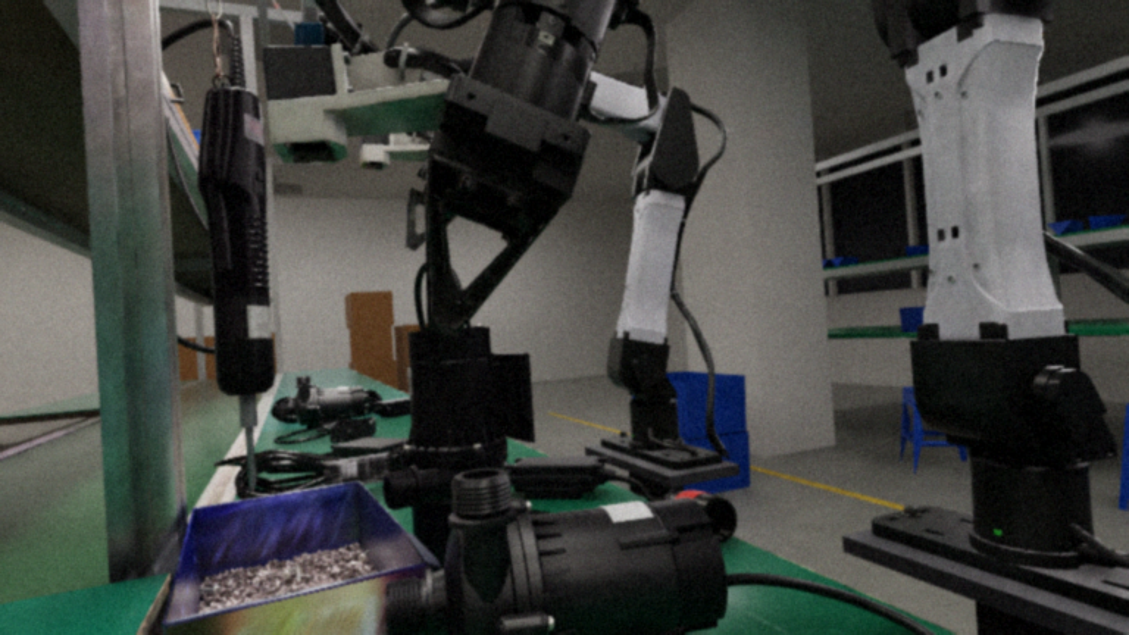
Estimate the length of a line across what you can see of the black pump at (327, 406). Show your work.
Real span ≈ 13.6 cm
Opposite edges: (295, 400), (364, 414)
Span in the image = √((364 - 295)² + (414 - 400)²) = 70 px
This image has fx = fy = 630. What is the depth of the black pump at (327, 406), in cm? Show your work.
Distance from the camera = focal length × real span / span in the image = 630 × 13.6 / 70 = 122.4 cm
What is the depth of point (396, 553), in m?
0.403
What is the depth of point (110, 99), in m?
0.412
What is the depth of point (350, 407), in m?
1.291
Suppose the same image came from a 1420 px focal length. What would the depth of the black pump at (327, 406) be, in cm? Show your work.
Distance from the camera = focal length × real span / span in the image = 1420 × 13.6 / 70 = 275.9 cm
